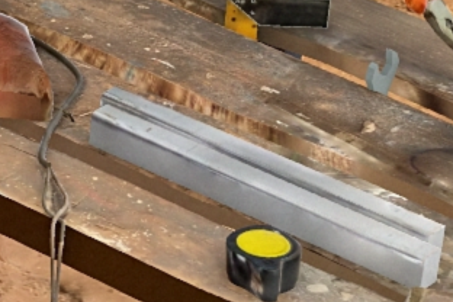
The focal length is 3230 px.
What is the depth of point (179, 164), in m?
3.450
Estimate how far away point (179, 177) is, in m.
3.457
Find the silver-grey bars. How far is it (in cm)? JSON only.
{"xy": [295, 201], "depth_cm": 336.6}
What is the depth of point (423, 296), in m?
3.203
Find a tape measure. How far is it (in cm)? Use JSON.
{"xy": [279, 257], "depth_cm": 326.8}
